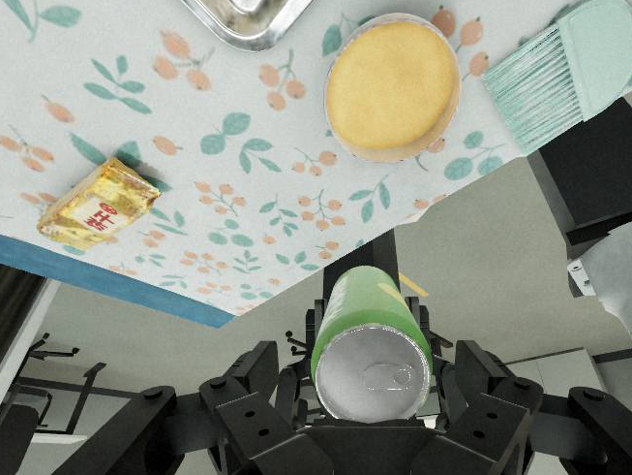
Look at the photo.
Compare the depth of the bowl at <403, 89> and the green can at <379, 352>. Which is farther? The bowl.
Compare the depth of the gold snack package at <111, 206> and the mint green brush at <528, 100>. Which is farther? The gold snack package.
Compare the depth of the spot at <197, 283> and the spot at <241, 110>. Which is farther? The spot at <197, 283>.
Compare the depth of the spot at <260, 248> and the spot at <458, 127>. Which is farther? The spot at <260, 248>.
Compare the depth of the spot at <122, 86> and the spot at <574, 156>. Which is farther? The spot at <574, 156>.
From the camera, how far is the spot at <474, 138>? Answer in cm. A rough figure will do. 36 cm.
